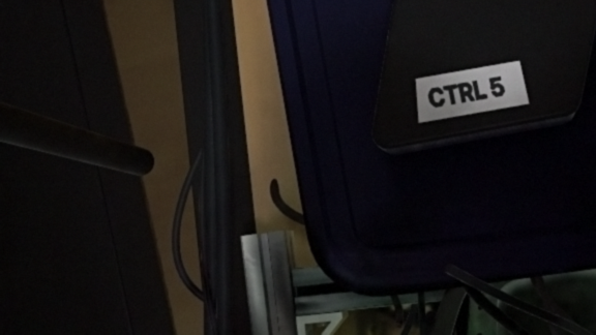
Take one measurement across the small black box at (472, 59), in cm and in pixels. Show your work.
True span ≈ 13.2 cm
Edges: (380, 76), (593, 37)
Span in pixels = √((593 - 380)² + (76 - 37)²) = 217 px
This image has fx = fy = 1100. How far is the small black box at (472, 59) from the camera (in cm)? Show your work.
Depth = focal length × true span / span in pixels = 1100 × 13.2 / 217 = 66.9 cm
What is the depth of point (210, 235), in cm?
94.5
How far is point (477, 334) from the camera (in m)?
0.865
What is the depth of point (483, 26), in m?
0.683
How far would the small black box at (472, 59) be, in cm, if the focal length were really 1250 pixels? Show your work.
Depth = focal length × true span / span in pixels = 1250 × 13.2 / 217 = 76.0 cm
